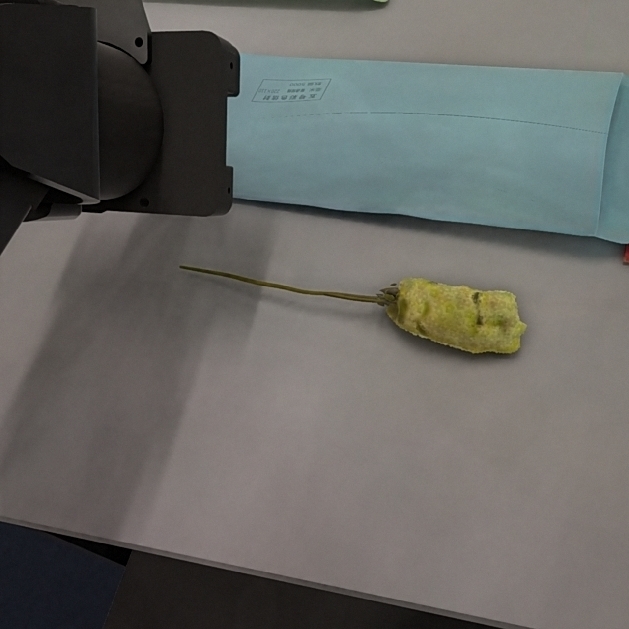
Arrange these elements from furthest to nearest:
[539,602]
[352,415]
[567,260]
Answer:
1. [567,260]
2. [352,415]
3. [539,602]

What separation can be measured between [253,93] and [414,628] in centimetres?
55.7

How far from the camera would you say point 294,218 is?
1.046 ft

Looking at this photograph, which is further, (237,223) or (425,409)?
(237,223)

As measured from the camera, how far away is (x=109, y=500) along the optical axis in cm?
25.9

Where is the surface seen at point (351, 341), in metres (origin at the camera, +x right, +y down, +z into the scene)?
(0.016, 0.012, 0.278)

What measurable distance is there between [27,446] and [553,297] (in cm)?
23.5

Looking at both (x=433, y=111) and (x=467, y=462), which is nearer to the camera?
(x=467, y=462)

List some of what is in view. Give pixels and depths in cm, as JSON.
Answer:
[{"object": "yellow dried flower", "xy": [444, 312], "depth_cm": 24.8}]

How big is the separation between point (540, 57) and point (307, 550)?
0.28 metres

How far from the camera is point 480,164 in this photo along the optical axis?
11.32 inches

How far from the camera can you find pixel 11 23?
15.1 cm

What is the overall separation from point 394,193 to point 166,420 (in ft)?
0.47

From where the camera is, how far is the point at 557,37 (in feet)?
1.16

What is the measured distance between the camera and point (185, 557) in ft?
0.82

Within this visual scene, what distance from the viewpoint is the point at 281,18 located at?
0.40 meters

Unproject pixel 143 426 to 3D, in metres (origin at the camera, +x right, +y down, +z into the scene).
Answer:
(-0.073, 0.048, 0.273)

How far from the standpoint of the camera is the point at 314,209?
0.32 metres
